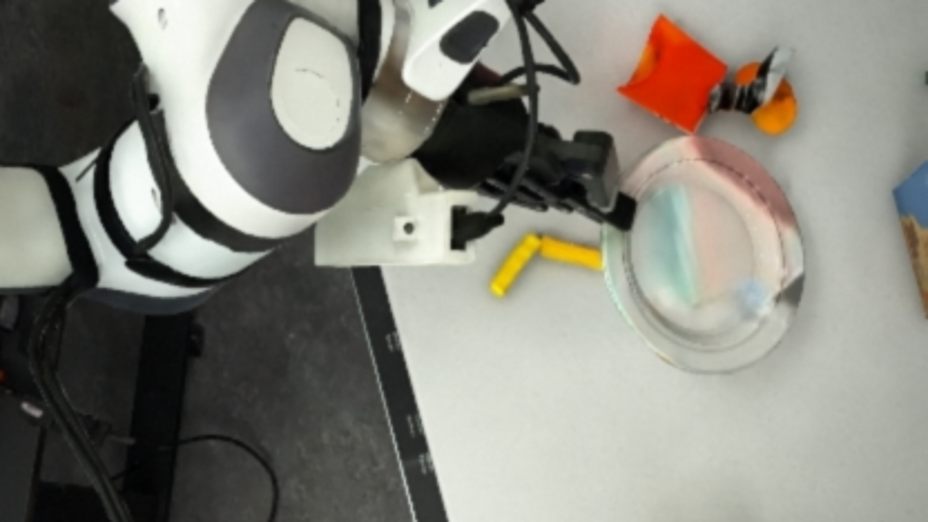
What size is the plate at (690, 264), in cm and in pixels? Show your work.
Real size ≈ 16.0 cm
Edges: (622, 173), (785, 335)
Size in the image = √((785 - 622)² + (335 - 173)²) = 230 px
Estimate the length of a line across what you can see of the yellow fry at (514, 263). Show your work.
Real size ≈ 5.3 cm
Edges: (493, 292), (535, 236)
Size in the image = √((535 - 493)² + (292 - 236)²) = 70 px
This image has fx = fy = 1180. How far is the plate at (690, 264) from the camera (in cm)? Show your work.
Depth = focal length × real size / size in the image = 1180 × 16.0 / 230 = 82.1 cm
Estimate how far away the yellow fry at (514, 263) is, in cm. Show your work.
Depth = focal length × real size / size in the image = 1180 × 5.3 / 70 = 89.3 cm
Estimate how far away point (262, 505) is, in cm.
172.9
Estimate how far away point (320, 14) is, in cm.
59.3
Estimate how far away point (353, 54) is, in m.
0.572
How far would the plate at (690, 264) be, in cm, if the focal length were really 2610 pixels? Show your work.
Depth = focal length × real size / size in the image = 2610 × 16.0 / 230 = 181.6 cm
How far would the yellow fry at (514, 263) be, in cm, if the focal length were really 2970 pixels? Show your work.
Depth = focal length × real size / size in the image = 2970 × 5.3 / 70 = 224.9 cm
